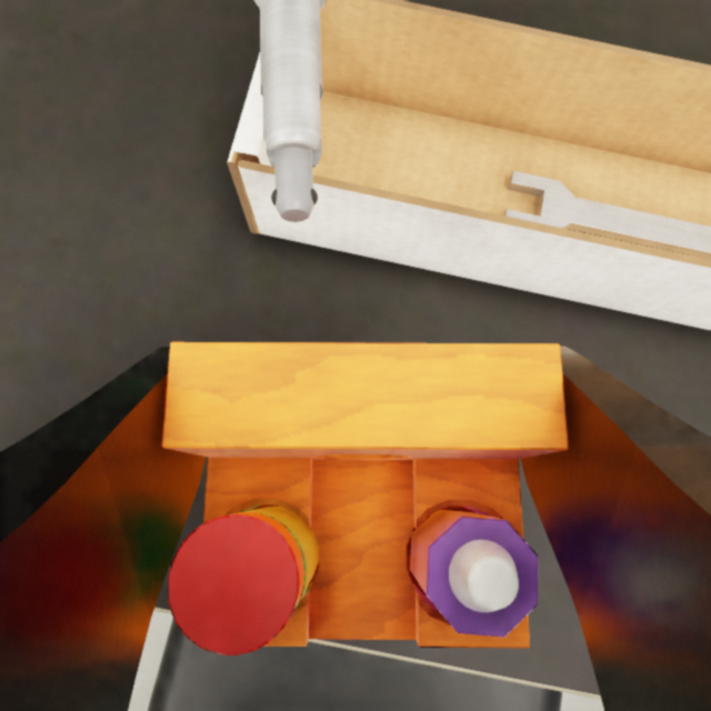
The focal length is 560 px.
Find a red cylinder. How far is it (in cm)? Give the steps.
Pixel: (248, 579)
Endpoints: (236, 513), (236, 655)
Size in the image = 655 - 513 = 142 px
Real size ≈ 1.8 cm
Distance = focal length * real size / size in the image = 560 * 1.8 / 142 = 7.1 cm
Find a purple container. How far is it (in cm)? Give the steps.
Pixel: (499, 594)
Endpoints: (434, 605), (516, 532)
Size in the image = sqrt((516 - 434)^2 + (605 - 532)^2) = 110 px
Real size ≈ 1.7 cm
Distance = focal length * real size / size in the image = 560 * 1.7 / 110 = 8.7 cm
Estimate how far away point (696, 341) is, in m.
0.210
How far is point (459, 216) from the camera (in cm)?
16.5
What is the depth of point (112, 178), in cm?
21.6
